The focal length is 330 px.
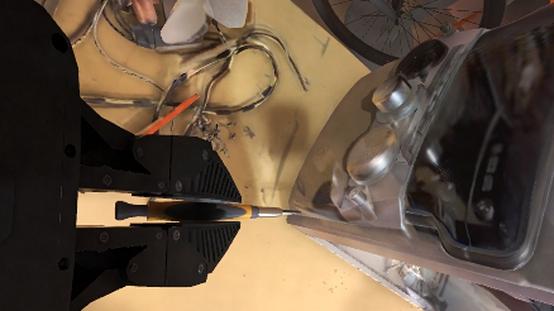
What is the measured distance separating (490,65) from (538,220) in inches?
5.95

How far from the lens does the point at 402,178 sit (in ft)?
0.85

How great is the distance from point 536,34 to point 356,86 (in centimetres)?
24.6

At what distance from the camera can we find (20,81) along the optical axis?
7.3cm

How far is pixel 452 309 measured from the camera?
481mm

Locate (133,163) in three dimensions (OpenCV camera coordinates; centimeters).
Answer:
(-4.7, 0.5, 12.6)

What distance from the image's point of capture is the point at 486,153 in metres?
0.21

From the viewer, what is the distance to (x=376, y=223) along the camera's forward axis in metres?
0.28

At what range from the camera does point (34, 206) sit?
7.2cm

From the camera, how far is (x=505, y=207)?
7.17 inches

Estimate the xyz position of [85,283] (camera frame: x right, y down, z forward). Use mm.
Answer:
(-55, 40, 106)

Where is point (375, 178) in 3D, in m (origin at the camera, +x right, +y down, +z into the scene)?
(0.093, 0.023, 0.282)

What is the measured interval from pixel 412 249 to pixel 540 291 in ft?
0.31

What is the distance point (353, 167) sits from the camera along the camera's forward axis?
0.30 metres

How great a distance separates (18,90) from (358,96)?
394 millimetres

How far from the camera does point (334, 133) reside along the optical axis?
0.41 m
